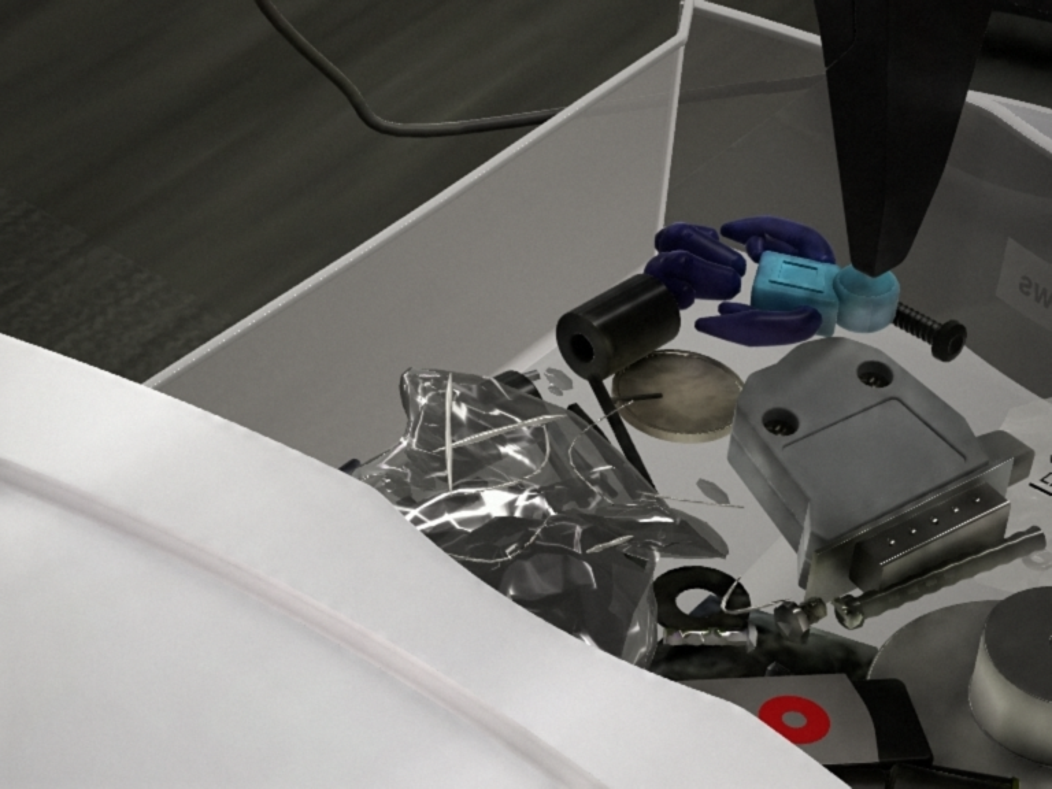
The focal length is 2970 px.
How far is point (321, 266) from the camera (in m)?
2.035
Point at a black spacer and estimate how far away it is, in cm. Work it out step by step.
Position in the image: (634, 319)
Edges: (563, 358), (673, 296)
Size in pixels = √((673 - 563)² + (358 - 296)²) = 126 px
Physical size ≈ 2.0 cm
Distance = focal length × physical size / size in pixels = 2970 × 2.0 / 126 = 47.1 cm
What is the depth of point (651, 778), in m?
0.325
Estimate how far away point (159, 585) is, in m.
0.350
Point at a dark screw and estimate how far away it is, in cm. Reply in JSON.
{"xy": [947, 333], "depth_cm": 47.6}
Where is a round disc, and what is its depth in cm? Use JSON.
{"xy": [696, 388], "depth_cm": 46.7}
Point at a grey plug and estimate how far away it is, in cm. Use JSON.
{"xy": [874, 482], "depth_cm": 43.5}
